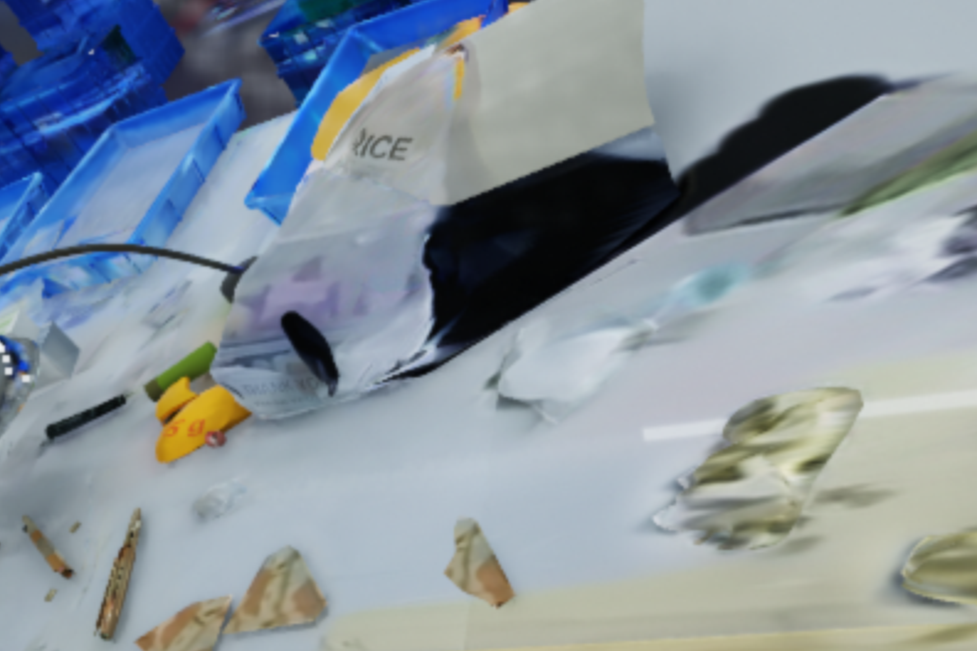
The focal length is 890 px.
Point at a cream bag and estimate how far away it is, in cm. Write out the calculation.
Location: (556, 109)
Endpoints: (360, 177), (643, 35)
Size in the image = sqrt((643 - 360)**2 + (177 - 35)**2) = 317 px
Actual size ~ 37.4 cm
Distance = focal length * actual size / size in the image = 890 * 37.4 / 317 = 105.0 cm
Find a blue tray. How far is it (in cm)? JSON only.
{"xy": [117, 205], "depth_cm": 175.5}
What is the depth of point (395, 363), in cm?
100.7
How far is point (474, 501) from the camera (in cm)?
84.2
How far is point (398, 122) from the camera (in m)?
1.065
